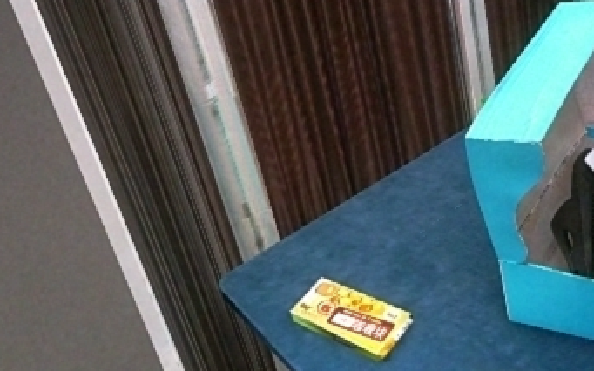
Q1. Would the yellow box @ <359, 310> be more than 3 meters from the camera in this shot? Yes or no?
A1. no

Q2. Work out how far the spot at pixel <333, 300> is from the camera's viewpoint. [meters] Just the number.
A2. 1.65

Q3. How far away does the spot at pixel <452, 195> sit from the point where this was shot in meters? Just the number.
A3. 1.79

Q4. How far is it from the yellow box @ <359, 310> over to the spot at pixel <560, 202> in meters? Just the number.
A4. 0.31

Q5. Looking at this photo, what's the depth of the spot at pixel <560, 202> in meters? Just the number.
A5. 1.67

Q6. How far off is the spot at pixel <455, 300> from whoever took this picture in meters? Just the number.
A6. 1.63

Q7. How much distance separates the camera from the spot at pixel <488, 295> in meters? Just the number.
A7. 1.63

